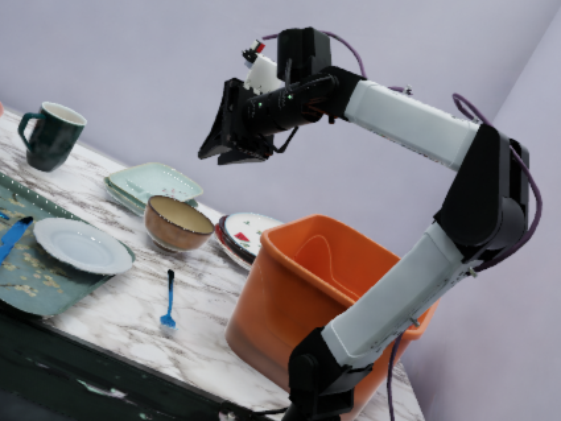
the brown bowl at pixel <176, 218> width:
4.7 inches
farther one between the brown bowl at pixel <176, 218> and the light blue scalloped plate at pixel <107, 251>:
the brown bowl
